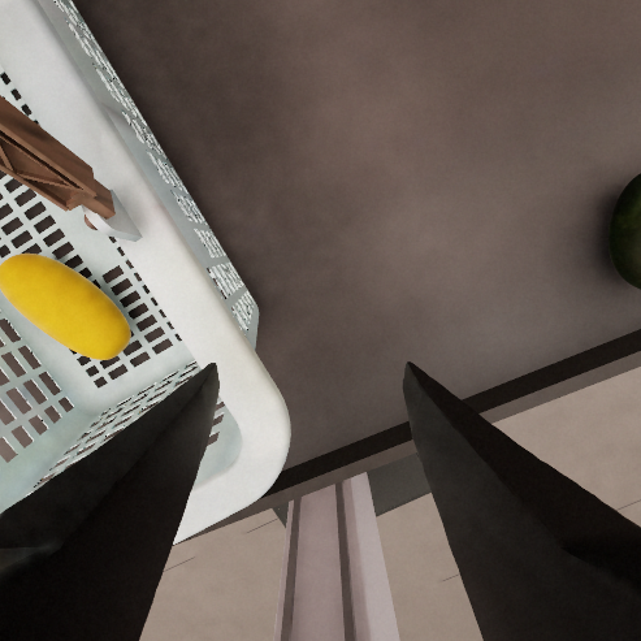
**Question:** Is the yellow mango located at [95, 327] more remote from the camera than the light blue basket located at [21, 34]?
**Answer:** Yes.

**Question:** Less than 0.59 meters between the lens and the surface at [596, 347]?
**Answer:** Yes.

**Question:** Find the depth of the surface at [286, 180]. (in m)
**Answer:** 0.294 meters.

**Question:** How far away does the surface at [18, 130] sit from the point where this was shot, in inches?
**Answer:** 2.9 inches.

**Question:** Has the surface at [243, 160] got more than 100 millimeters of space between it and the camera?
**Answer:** Yes.

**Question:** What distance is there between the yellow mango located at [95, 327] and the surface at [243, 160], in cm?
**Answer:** 19.5 centimeters.

